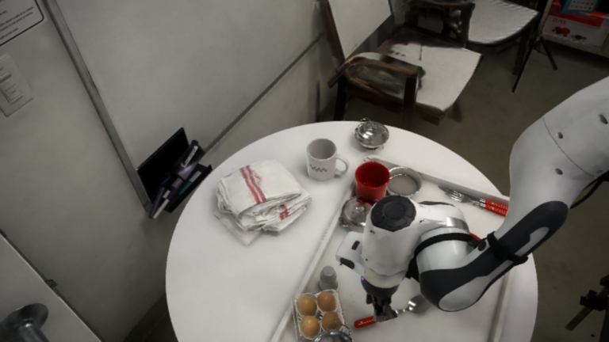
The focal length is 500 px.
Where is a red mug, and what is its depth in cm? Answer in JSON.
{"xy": [371, 173], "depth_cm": 135.2}
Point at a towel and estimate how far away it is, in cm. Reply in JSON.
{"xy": [269, 192], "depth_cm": 126.9}
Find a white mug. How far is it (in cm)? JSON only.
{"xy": [326, 160], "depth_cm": 131.9}
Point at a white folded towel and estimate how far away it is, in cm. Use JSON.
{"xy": [240, 224], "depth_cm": 126.3}
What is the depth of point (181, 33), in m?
1.379
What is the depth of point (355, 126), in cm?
152.8
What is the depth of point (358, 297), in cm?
116.7
